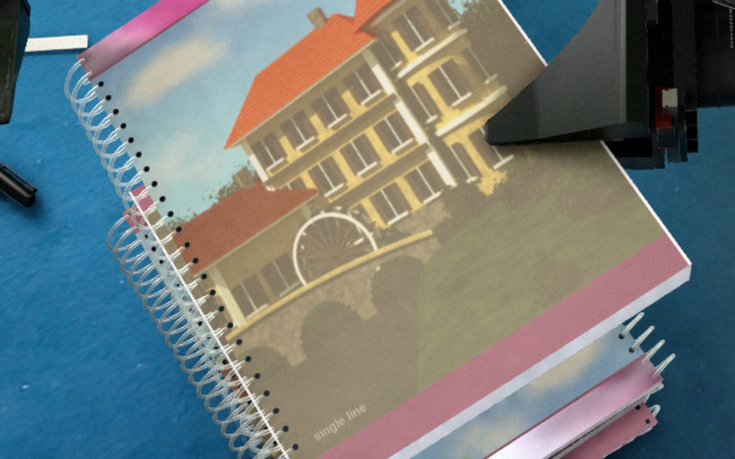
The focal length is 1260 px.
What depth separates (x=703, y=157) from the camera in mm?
884

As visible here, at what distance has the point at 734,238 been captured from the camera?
0.86 meters

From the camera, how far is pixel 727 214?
34.11 inches

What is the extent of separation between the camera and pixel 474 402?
1.972 ft

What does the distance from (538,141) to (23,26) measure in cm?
29.7

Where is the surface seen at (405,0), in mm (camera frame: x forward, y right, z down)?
(670, 21, -122)

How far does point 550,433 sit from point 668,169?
0.779ft

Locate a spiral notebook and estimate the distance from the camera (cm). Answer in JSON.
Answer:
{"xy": [378, 212], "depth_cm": 64.2}

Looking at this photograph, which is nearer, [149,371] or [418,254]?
[418,254]

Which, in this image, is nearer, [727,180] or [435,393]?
[435,393]

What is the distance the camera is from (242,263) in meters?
0.65

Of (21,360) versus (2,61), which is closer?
(2,61)

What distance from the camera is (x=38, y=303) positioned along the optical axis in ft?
2.89

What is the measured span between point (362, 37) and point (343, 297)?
0.14 metres

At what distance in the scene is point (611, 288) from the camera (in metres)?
0.60

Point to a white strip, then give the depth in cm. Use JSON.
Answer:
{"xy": [69, 44], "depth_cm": 95.7}

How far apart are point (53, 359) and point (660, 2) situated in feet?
1.56

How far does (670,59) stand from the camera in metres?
0.61

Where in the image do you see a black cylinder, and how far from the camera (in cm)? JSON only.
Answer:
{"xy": [12, 189], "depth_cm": 90.0}

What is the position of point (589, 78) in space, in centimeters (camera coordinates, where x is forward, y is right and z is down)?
(61.0, 10.8, -7.3)
